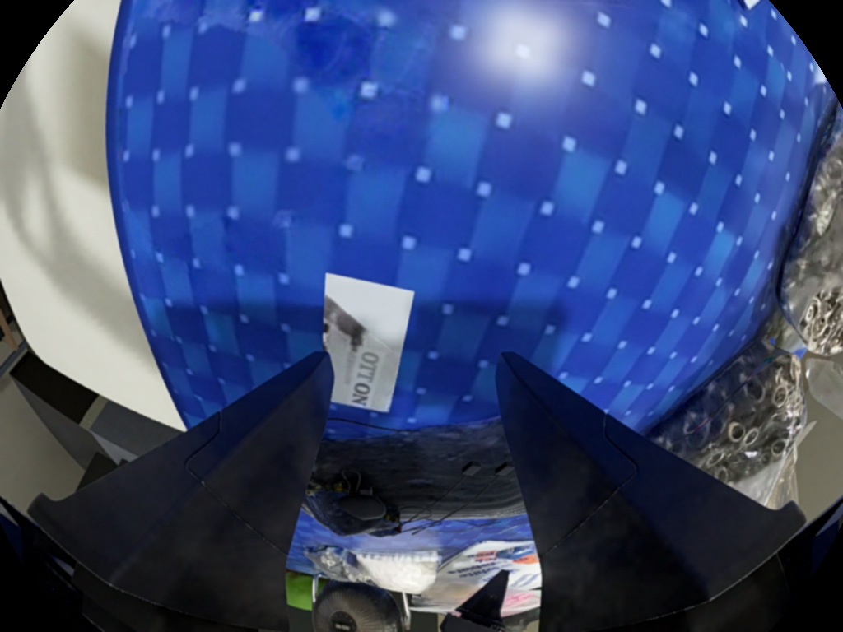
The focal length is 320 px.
Do I correct left or right to get aligned with the point at <77, 355>?
=> left
In the approach direction, what's the distance between the fingertips and the point at <65, 237>?
=> 3 inches
Is the point at <77, 355> beyond where the jaws end up after a 4 inches advance along their pointing direction?
=> no
Are my finger tips less than 2 inches off from the point at <405, 446>?
=> no
